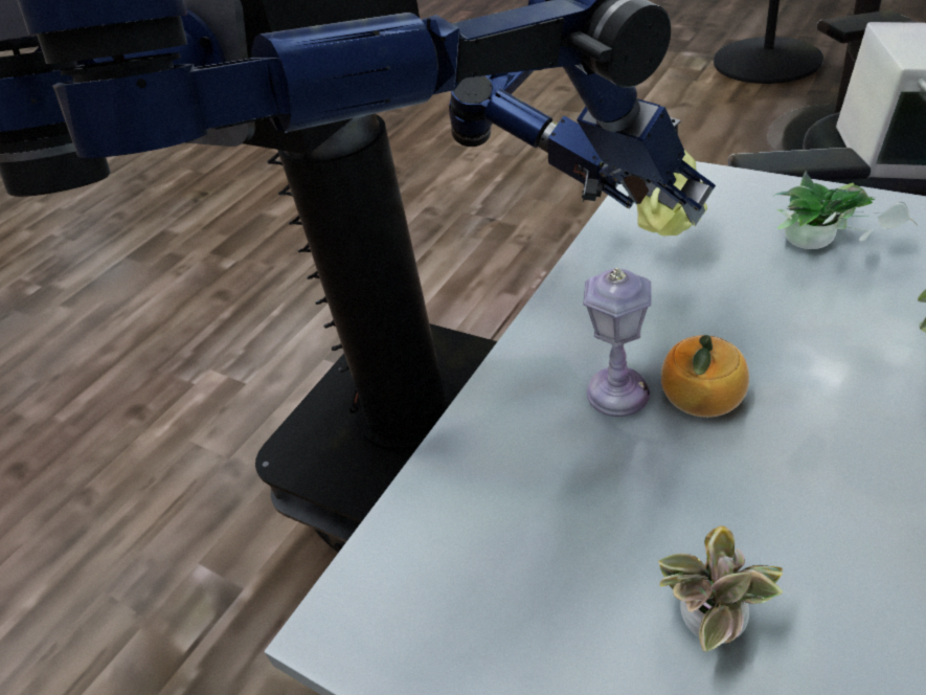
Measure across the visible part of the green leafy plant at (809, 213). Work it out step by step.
Actual span ≈ 11.7 cm
Endpoints: (784, 233), (850, 183)
Span in pixels = √((850 − 784)² + (233 − 183)²) = 83 px
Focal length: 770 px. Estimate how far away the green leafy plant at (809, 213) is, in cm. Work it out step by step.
Distance from the camera = focal length × actual span ÷ span in pixels = 770 × 11.7 ÷ 83 = 108.5 cm
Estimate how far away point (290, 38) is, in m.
0.46
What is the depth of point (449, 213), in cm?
271.1
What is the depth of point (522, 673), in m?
0.71
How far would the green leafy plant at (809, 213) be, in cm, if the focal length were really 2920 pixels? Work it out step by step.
Distance from the camera = focal length × actual span ÷ span in pixels = 2920 × 11.7 ÷ 83 = 411.6 cm
